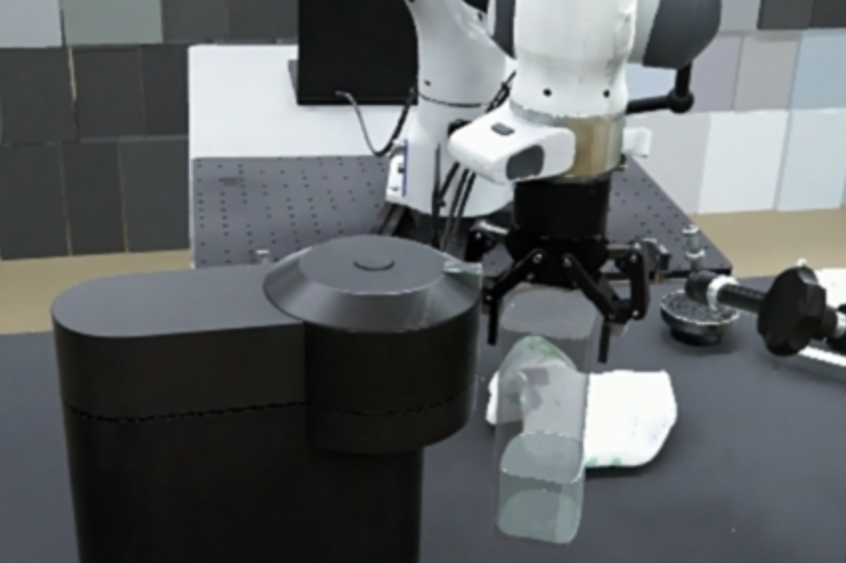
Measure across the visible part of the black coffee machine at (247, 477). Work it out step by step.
Actual size ≈ 25.7 cm
Edges: (66, 439), (421, 515)
Size in the image = √((421 - 66)² + (515 - 439)²) = 363 px
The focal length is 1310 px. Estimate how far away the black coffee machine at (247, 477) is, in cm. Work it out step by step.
Depth = focal length · actual size / size in the image = 1310 · 25.7 / 363 = 92.7 cm
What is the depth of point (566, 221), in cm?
99.2
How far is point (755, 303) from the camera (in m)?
1.12
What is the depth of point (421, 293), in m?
0.87
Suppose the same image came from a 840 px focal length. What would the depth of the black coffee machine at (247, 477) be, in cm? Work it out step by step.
Depth = focal length · actual size / size in the image = 840 · 25.7 / 363 = 59.5 cm
